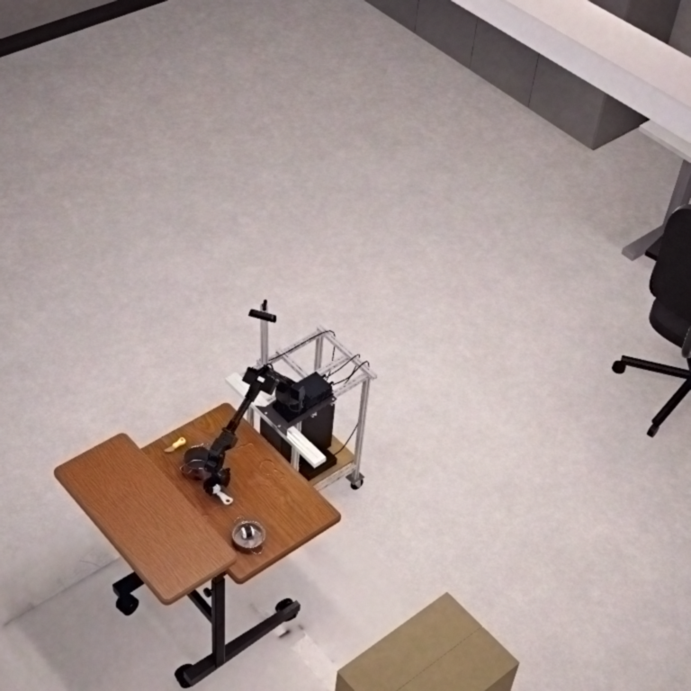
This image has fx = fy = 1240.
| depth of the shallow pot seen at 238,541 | 382 centimetres |
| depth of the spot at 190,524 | 369 centimetres |
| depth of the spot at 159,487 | 378 centimetres |
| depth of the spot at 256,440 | 411 centimetres |
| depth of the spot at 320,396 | 417 centimetres |
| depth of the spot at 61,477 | 378 centimetres |
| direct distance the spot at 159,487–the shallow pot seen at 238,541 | 29 centimetres |
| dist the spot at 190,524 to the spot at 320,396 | 71 centimetres |
